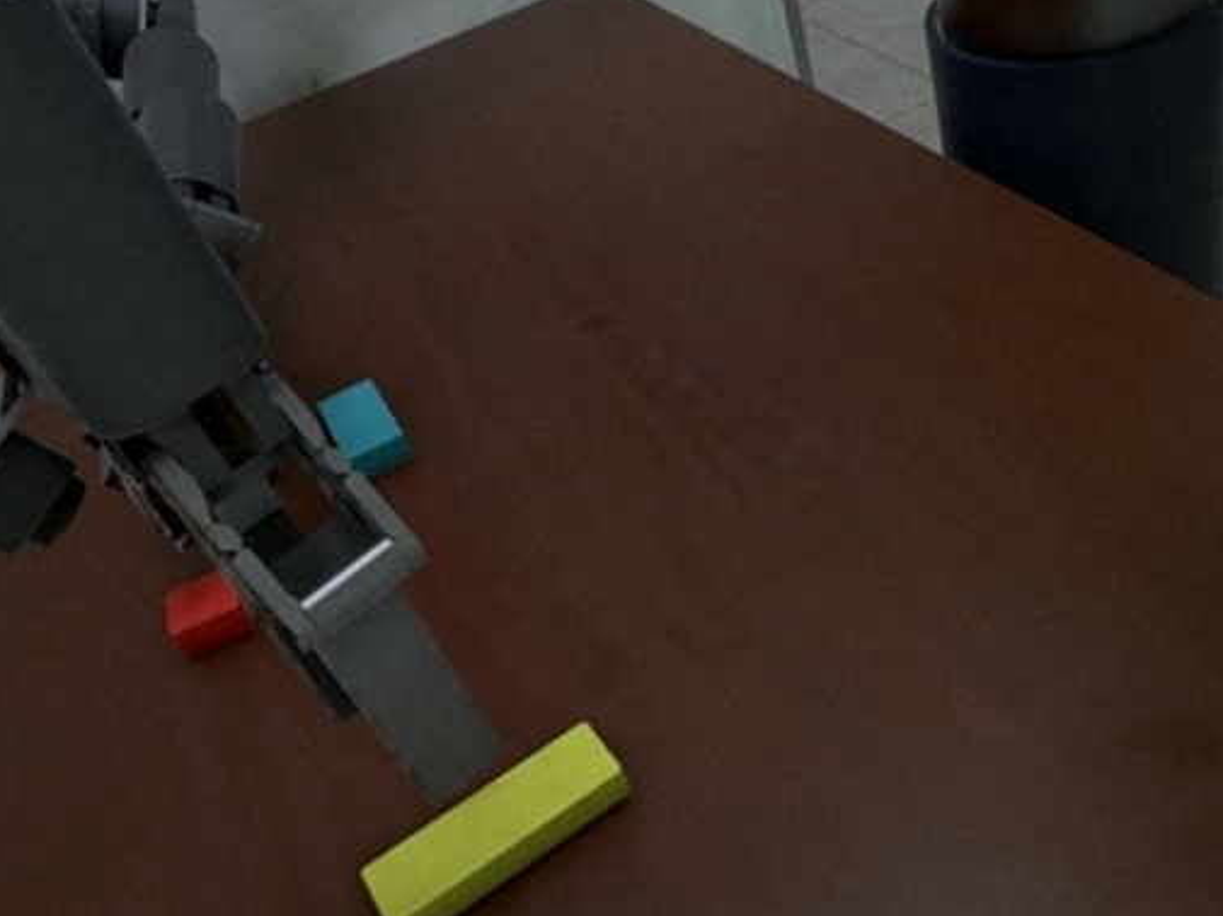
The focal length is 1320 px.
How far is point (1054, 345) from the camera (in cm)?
60.4
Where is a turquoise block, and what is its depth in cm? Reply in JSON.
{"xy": [379, 442], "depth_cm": 62.6}
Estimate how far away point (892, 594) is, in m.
0.507
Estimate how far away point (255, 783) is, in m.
0.498
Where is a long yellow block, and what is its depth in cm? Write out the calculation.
Position in the image: (541, 793)
Opposite edges: (380, 911), (612, 757)
Span in pixels = √((612 − 380)² + (911 − 757)²) = 278 px
Real span ≈ 8.8 cm
Depth = focal length × real span / span in pixels = 1320 × 8.8 / 278 = 41.8 cm
